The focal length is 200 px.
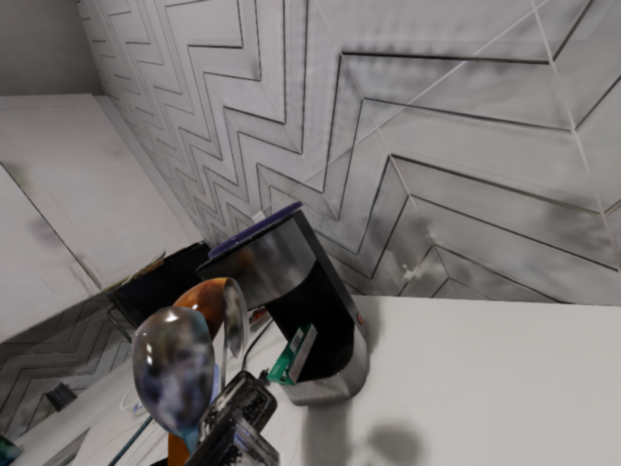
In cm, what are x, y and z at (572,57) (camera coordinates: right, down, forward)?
(20.9, -14.0, 15.8)

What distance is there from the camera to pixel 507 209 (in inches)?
8.96

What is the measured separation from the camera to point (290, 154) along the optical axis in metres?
0.406

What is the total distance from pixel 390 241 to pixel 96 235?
1275 millimetres

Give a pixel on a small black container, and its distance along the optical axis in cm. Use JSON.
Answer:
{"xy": [60, 391], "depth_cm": 91.9}

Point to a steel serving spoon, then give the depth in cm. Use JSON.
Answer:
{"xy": [167, 377], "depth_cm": 13.8}

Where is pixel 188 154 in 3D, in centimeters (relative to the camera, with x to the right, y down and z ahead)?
(-45.9, -29.4, 74.4)

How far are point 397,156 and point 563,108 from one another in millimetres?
143

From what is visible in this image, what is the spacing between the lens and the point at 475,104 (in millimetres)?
204

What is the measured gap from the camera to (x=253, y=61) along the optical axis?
357 millimetres

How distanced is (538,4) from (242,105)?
436 millimetres

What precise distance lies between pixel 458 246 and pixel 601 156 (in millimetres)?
145

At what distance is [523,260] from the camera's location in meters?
0.240

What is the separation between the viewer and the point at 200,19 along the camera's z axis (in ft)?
1.279

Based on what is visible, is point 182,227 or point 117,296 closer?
point 117,296

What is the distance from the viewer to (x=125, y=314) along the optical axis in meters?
0.711

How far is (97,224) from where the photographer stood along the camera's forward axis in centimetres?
93.1

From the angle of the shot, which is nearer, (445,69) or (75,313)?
(445,69)
